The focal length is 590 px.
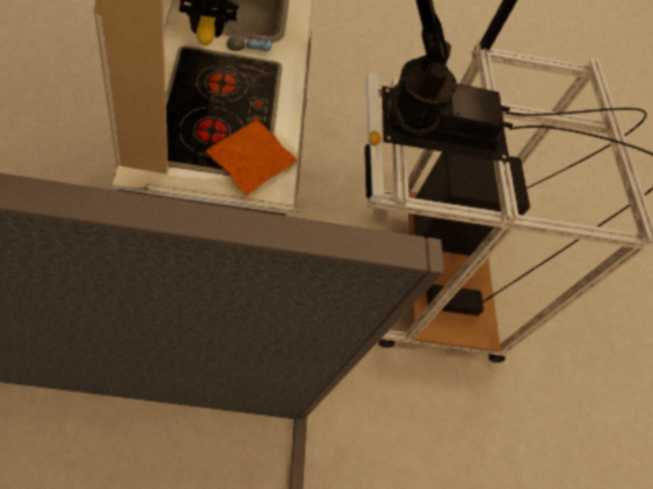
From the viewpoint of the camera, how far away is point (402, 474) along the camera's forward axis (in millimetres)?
1423

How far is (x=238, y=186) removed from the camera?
0.893 m

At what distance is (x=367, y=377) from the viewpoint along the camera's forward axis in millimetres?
1521

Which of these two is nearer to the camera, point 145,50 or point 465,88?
point 145,50

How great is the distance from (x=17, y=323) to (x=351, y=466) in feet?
2.728

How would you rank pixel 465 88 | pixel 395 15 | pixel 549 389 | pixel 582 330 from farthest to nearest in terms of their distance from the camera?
pixel 395 15
pixel 582 330
pixel 549 389
pixel 465 88

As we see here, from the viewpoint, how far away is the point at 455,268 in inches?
63.94

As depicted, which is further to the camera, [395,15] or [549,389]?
[395,15]

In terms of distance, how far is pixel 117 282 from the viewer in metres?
0.725

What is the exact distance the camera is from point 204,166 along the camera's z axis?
2.967ft

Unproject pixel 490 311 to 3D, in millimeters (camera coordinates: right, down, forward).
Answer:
(423, 169, 1580)

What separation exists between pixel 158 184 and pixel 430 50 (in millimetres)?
484

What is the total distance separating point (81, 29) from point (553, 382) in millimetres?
1835

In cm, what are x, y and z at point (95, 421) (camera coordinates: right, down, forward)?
(-52.5, 39.8, 133.0)

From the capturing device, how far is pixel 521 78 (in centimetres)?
223.7

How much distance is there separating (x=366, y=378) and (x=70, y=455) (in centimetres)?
70.9

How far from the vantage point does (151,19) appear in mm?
636
